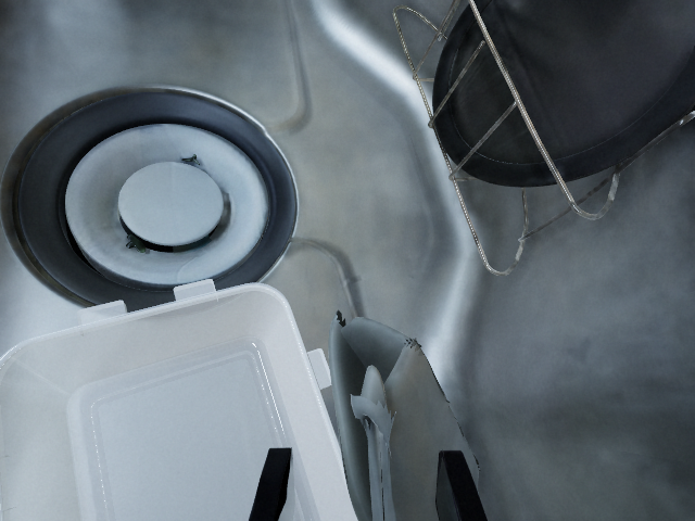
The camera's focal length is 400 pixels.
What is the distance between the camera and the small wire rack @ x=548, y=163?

7.9 in

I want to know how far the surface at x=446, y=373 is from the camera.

10.9 in

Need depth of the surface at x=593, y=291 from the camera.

7.8 in

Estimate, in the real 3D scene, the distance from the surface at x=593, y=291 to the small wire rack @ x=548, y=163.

2.6 in

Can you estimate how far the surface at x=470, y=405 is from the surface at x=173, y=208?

10.0 in

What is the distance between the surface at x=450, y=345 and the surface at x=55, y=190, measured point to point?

11.8 in

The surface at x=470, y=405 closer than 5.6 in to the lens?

No

